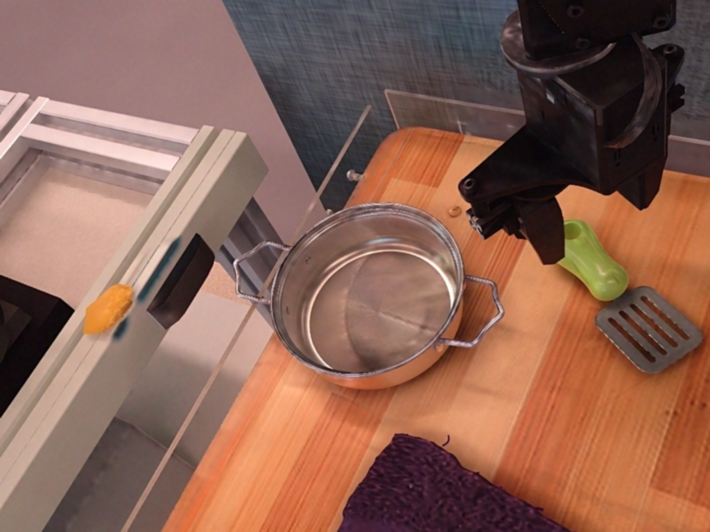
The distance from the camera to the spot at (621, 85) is 0.24 m.
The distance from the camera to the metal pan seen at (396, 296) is 0.40 m.
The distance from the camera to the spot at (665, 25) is 0.23 m.
